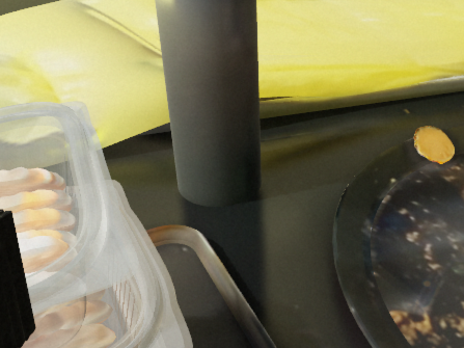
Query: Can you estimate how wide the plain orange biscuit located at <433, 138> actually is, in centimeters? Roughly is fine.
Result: Just about 4 cm.
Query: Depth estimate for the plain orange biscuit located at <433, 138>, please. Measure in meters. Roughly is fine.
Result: It's 0.53 m away.
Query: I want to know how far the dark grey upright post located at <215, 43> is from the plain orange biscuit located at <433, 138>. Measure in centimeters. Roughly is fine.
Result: Estimated: 24 cm.
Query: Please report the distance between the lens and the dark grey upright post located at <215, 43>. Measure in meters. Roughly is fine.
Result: That's 0.38 m.
